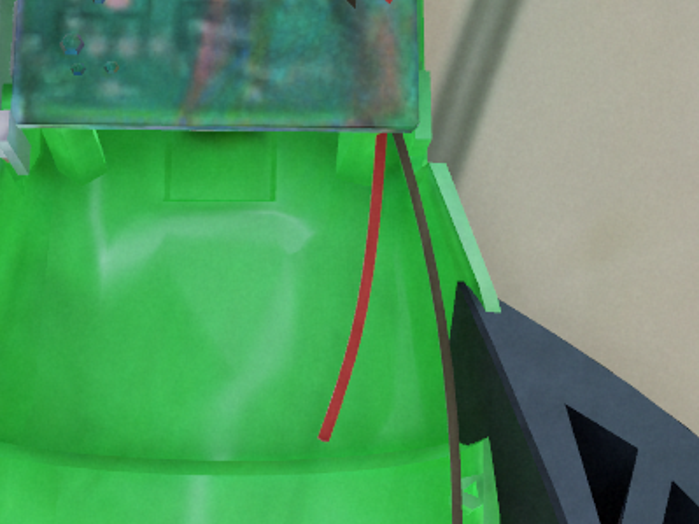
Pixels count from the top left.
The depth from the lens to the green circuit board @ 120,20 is 121 millimeters.
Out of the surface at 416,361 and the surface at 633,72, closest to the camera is the surface at 416,361.
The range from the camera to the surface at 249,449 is 139 millimeters.
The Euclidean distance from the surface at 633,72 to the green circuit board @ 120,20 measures 70 millimeters.
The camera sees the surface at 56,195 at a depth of 133 millimeters.
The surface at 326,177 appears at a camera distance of 137 millimeters.
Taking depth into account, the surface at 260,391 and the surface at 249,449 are 6 millimeters apart.
